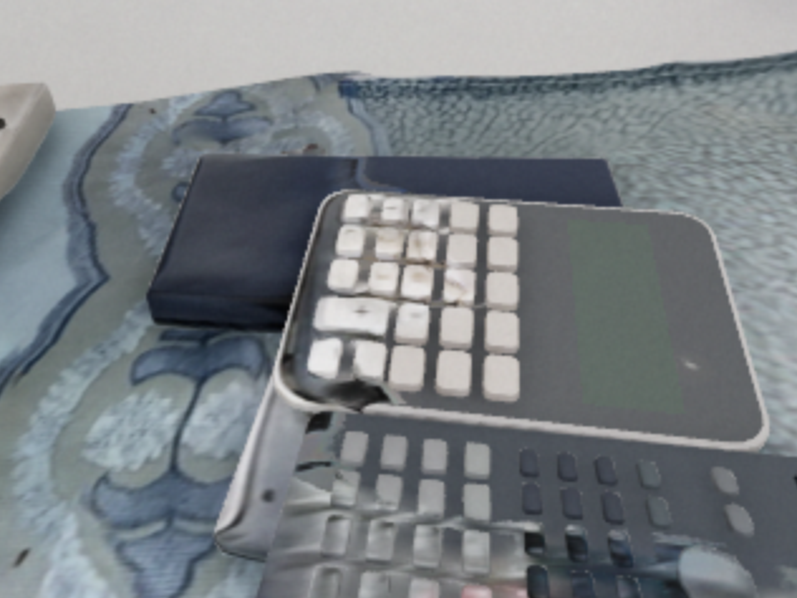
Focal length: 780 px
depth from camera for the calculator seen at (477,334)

203 millimeters.

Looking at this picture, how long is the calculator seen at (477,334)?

117 millimeters.

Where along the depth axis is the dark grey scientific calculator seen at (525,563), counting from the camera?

148 millimeters.

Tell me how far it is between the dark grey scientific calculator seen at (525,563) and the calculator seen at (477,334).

66 millimeters.

